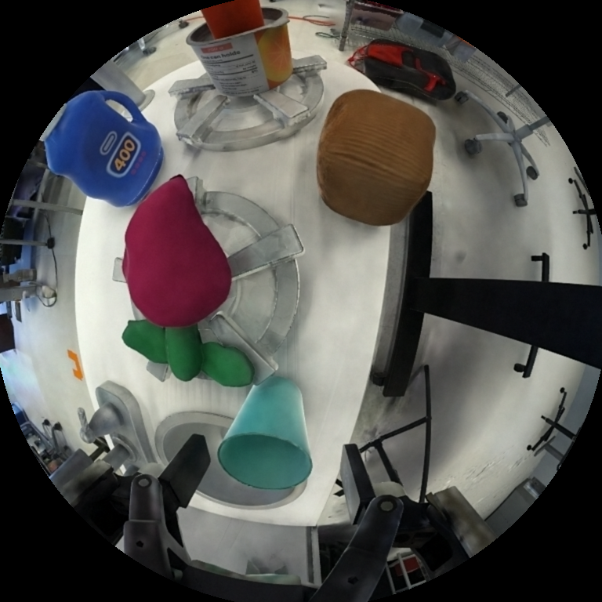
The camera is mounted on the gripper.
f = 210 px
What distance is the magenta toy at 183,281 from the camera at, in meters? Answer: 0.075 meters
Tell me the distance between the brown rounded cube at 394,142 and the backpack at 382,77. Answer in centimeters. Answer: 90.9 centimeters
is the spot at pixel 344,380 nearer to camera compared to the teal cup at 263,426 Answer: nope
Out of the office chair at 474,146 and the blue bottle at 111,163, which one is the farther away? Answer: the office chair
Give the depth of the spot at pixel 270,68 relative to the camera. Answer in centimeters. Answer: 7.7 centimeters
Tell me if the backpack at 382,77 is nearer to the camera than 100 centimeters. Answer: yep
